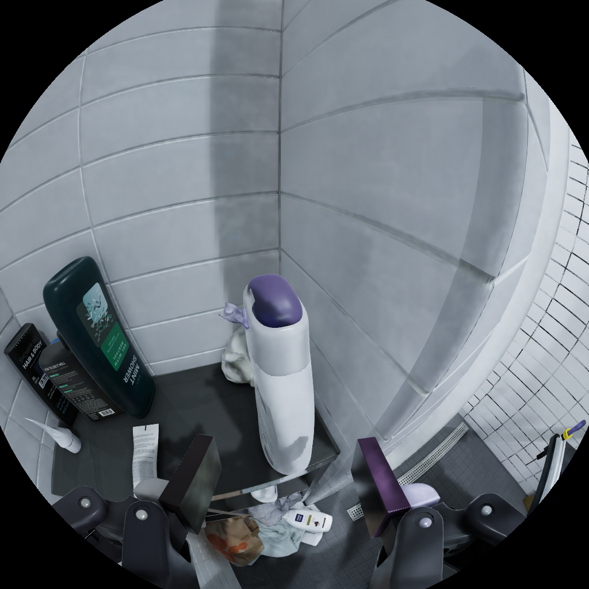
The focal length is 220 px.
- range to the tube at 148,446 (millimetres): 190
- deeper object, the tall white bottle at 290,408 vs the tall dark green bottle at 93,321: tall dark green bottle
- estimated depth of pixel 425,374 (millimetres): 101
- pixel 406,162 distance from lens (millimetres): 85
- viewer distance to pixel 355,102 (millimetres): 97
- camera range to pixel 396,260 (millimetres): 110
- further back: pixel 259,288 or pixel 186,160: pixel 186,160
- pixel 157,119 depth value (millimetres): 146
